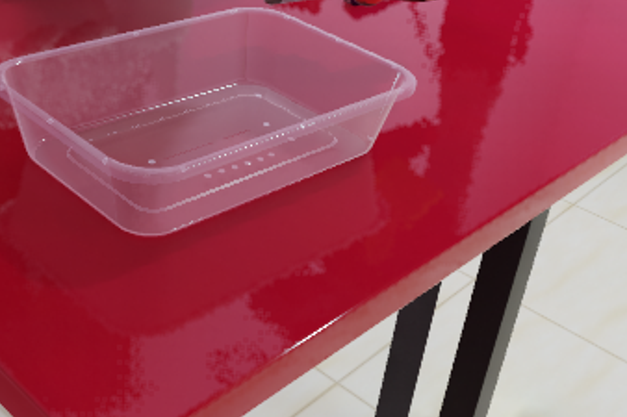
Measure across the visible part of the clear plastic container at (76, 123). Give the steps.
True size ≈ 18.0 cm
Opposite edges: (31, 159), (411, 73)
Apparent size = √((411 - 31)² + (159 - 73)²) = 390 px
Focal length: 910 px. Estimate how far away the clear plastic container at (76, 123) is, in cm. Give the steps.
Distance = focal length × true size / apparent size = 910 × 18.0 / 390 = 42.0 cm
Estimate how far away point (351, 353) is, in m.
1.407
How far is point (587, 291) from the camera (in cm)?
160.6
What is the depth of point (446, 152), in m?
0.445
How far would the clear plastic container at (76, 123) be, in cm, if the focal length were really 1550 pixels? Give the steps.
Distance = focal length × true size / apparent size = 1550 × 18.0 / 390 = 71.5 cm
